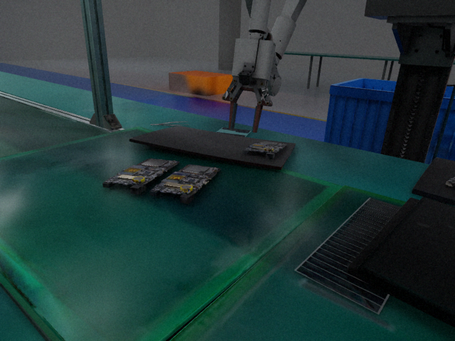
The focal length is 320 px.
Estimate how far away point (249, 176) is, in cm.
61.6
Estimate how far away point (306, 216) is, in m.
0.48
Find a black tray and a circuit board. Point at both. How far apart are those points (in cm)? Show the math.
Black tray: pixel (235, 148), depth ≈ 75.7 cm
Circuit board: pixel (253, 147), depth ≈ 72.4 cm
Difference across the image ≈ 4.1 cm
Depth difference = 75.7 - 72.4 = 3.3 cm
Total distance = √(difference across the image² + depth difference²) = √(4.1² + 3.3²) = 5.3 cm
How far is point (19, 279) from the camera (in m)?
0.34
